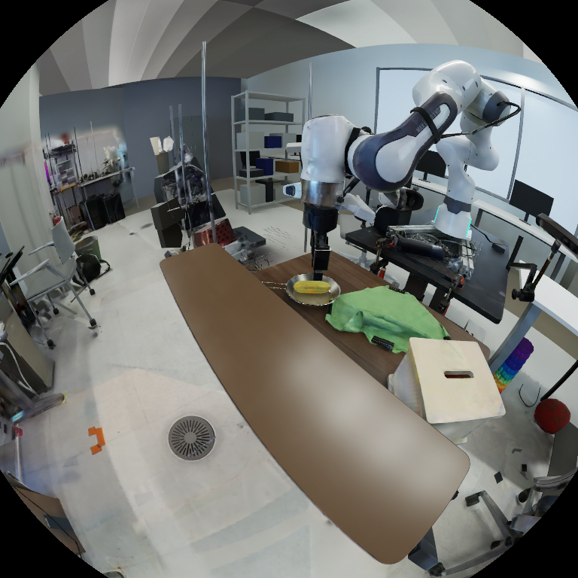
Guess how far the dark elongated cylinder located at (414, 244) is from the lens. 669 mm
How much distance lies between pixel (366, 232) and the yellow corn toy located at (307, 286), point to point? 423 mm
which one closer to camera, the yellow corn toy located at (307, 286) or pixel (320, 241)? Pixel (320, 241)
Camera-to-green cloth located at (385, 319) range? 481 mm
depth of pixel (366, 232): 847 mm
